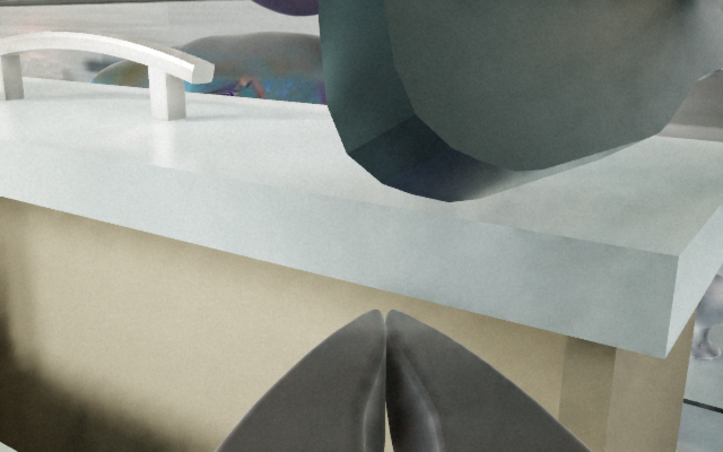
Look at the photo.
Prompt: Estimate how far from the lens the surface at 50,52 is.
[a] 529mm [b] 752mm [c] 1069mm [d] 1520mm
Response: [d]

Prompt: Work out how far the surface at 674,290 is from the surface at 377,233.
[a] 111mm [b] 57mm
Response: [b]

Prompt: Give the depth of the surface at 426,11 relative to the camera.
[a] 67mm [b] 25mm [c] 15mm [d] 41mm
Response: [a]

